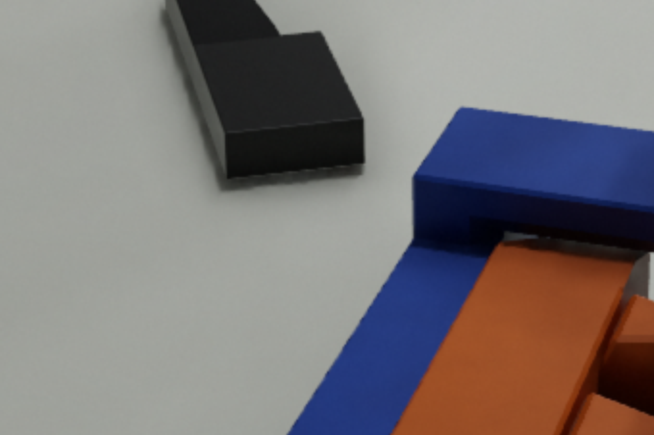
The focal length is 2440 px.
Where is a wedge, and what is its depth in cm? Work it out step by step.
Pixel: (276, 81)
Edges: (194, 86), (325, 40)
Span in the image = sqrt((325 - 194)^2 + (86 - 40)^2) = 139 px
Real span ≈ 1.7 cm
Depth = focal length * real span / span in the image = 2440 * 1.7 / 139 = 29.8 cm
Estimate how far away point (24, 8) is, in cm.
32.2
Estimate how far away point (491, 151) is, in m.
0.18
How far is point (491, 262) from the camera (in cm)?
16.9
